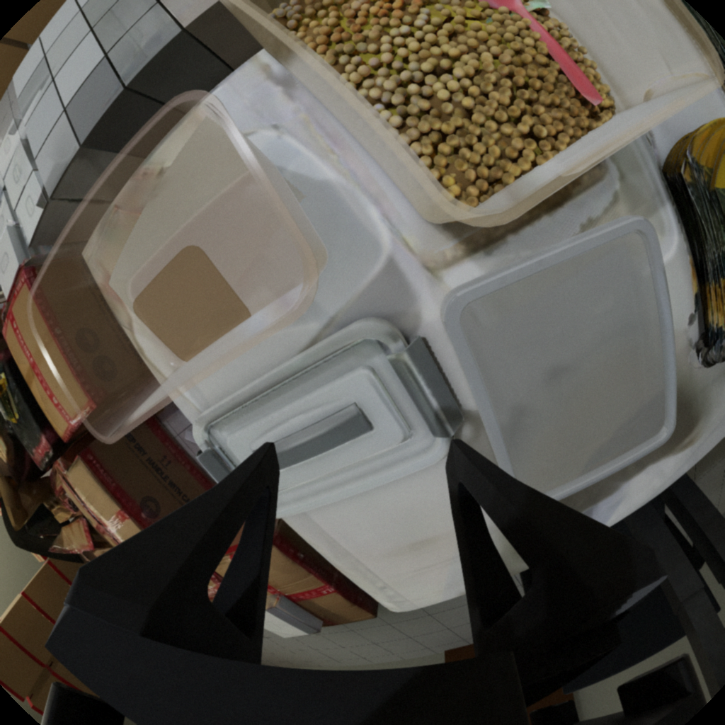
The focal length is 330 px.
- I'd like to know how much farther the flat brown square at (x=178, y=292) is than the clear tub at (x=143, y=205) from where the camera is.
A) 4.7 centimeters
B) 9.0 centimeters
C) 2.5 centimeters
D) 16.9 centimeters
- B)
- Between point (x=293, y=555) and point (x=711, y=272), which is at greater depth?
A) point (x=293, y=555)
B) point (x=711, y=272)
- A)
- Tell me if point (x=318, y=580) is nearer to the camera than 200 centimeters.
A) No
B) Yes
- B)
- Which is nearer to us in this shot, point (x=693, y=530) or point (x=153, y=68)?
A) point (x=153, y=68)
B) point (x=693, y=530)
- B)
